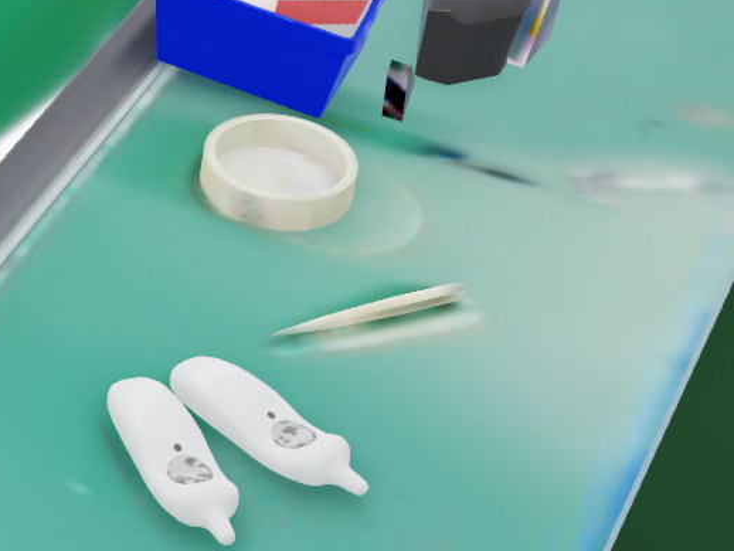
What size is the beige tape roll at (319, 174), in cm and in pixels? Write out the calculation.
Physical span ≈ 8.3 cm
Edge pixels: (202, 160), (354, 184)
Span in the image = √((354 − 202)² + (184 − 160)²) = 154 px
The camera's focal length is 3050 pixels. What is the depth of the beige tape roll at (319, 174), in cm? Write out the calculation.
Depth = focal length × physical span ÷ span in the image = 3050 × 8.3 ÷ 154 = 164.4 cm
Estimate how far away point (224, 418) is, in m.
1.475
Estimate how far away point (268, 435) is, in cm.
146.8
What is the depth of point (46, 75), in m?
1.759
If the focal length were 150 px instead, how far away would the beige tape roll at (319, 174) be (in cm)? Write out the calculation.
Depth = focal length × physical span ÷ span in the image = 150 × 8.3 ÷ 154 = 8.1 cm
